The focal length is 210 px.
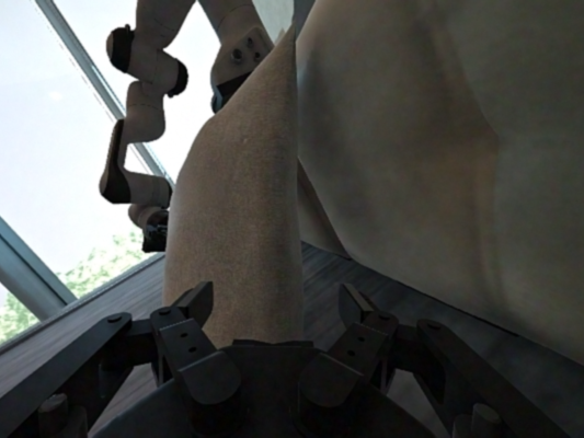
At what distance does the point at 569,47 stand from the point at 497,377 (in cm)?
11.7

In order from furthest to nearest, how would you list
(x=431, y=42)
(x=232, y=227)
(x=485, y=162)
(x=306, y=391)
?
(x=232, y=227), (x=485, y=162), (x=431, y=42), (x=306, y=391)

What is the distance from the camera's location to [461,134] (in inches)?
5.17

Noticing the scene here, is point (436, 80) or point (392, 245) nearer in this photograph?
point (436, 80)

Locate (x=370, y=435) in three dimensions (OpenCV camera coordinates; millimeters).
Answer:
(18, 50, 49)

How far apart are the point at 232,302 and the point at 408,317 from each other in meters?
0.238

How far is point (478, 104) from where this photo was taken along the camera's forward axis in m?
0.118

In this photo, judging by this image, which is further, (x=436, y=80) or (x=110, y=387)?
(x=436, y=80)

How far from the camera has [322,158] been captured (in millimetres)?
243

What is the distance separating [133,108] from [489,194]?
83.9 cm

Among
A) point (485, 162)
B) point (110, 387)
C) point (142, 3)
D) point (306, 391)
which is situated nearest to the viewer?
point (306, 391)

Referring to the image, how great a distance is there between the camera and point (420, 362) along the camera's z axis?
0.298ft

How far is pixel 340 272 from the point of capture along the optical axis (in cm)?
44.2

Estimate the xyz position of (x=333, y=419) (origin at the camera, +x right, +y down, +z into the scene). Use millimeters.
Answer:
(9, 44, 47)

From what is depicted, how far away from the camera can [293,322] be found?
19.8 centimetres

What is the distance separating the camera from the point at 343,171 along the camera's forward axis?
225mm

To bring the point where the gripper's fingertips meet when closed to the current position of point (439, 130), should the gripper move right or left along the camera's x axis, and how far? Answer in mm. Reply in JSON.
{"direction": "right", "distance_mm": 103}

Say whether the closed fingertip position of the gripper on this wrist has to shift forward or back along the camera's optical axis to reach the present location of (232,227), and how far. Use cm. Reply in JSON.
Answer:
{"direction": "forward", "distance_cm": 3.7}

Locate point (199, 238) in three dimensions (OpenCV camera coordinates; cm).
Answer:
(-9.0, 1.8, 19.4)

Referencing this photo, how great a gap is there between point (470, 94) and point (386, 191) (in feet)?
0.283

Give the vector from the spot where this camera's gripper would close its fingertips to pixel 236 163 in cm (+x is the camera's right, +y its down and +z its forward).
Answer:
(-3.8, -10.0, 3.1)

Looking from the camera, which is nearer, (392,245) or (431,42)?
(431,42)

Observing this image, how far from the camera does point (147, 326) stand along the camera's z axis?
0.291 ft

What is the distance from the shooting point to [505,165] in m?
0.125

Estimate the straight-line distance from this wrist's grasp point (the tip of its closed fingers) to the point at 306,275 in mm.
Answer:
353

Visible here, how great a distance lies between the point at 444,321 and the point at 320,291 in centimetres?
19.8

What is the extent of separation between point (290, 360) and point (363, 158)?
0.560ft
